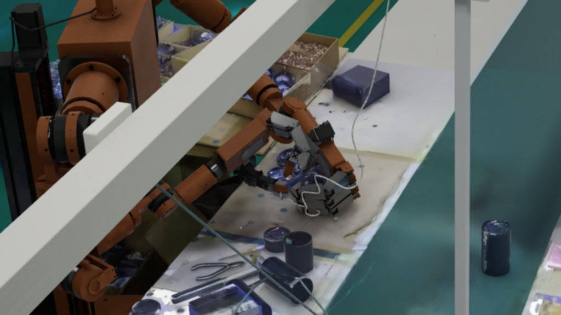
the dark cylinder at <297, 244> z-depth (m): 2.99
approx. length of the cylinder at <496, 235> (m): 0.13
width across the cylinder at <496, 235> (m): 0.06
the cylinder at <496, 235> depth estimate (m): 2.91
